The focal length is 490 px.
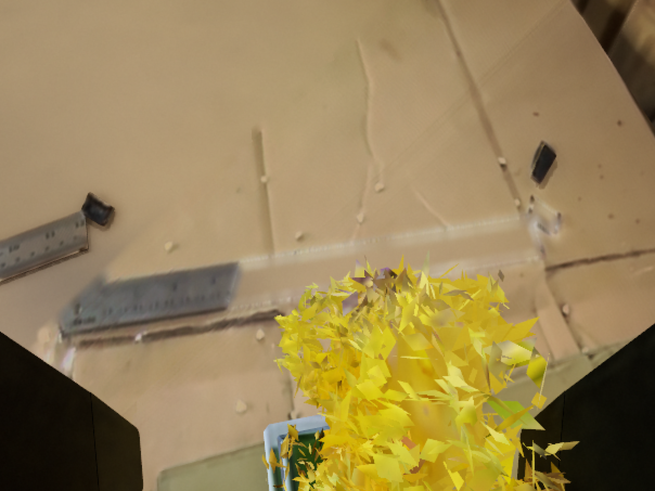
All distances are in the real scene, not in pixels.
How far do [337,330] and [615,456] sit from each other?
74 mm

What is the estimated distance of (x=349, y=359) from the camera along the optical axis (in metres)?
0.103

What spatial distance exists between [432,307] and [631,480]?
0.034m

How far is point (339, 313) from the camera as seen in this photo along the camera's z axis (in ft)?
0.357

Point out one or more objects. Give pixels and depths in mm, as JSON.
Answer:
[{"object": "small black block", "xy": [546, 156], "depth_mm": 373}, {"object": "yellow bonsai", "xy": [365, 480], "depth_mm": 68}]

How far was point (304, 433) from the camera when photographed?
23.6cm

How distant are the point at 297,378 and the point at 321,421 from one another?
0.419ft

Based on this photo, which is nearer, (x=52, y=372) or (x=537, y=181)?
(x=52, y=372)

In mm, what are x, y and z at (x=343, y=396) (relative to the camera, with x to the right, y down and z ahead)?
(3, 32, 103)

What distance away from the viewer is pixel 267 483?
260 millimetres

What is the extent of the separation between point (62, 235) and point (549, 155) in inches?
14.44

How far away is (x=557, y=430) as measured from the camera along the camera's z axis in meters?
0.067

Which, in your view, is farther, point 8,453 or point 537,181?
point 537,181

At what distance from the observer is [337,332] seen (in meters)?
0.121

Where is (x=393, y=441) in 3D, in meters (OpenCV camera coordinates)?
(0.009, 0.027, 0.065)

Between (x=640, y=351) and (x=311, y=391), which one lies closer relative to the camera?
(x=640, y=351)

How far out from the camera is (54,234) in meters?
0.357

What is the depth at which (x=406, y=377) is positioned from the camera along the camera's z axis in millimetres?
82
